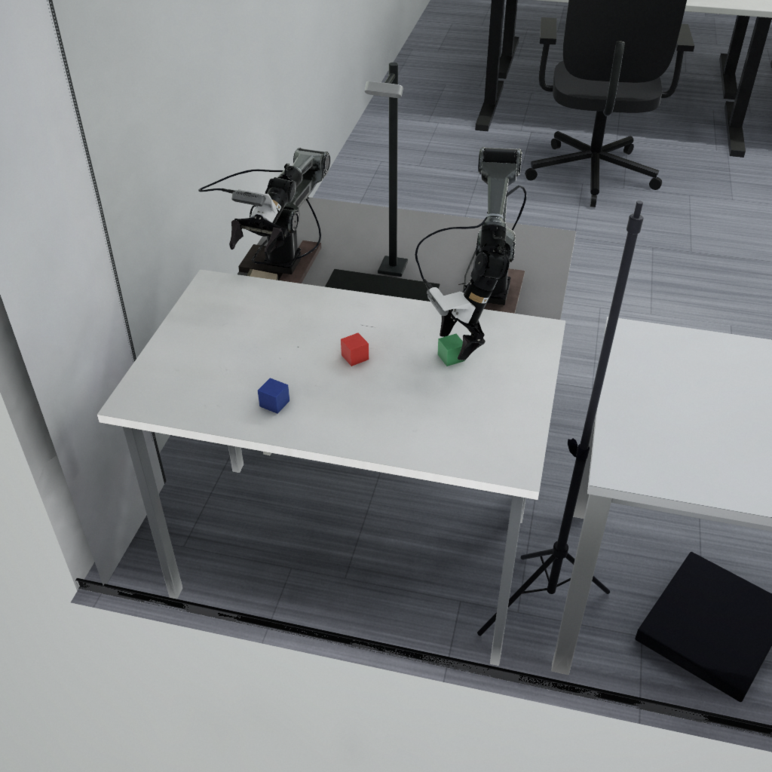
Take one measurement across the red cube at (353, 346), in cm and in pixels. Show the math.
Actual size: about 7.1 cm
Edges: (349, 335), (360, 363)
Apparent size = sqrt((360 - 349)^2 + (363 - 335)^2) = 30 px
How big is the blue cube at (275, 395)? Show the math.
Actual size: about 8.0 cm
Edges: (258, 389), (289, 401)
Apparent size = sqrt((289 - 258)^2 + (401 - 389)^2) = 33 px
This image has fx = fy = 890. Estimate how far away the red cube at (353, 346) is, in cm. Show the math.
Distance from the camera = focal length * actual size / apparent size = 890 * 7.1 / 30 = 210.6 cm
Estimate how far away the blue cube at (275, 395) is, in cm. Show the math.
Distance from the camera = focal length * actual size / apparent size = 890 * 8.0 / 33 = 215.8 cm
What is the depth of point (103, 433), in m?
2.38
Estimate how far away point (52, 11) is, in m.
1.88
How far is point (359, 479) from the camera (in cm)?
287.3
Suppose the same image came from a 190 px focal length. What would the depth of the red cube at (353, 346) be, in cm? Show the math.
Distance from the camera = focal length * actual size / apparent size = 190 * 7.1 / 30 = 45.0 cm
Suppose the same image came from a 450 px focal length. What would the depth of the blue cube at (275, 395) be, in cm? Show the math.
Distance from the camera = focal length * actual size / apparent size = 450 * 8.0 / 33 = 109.1 cm
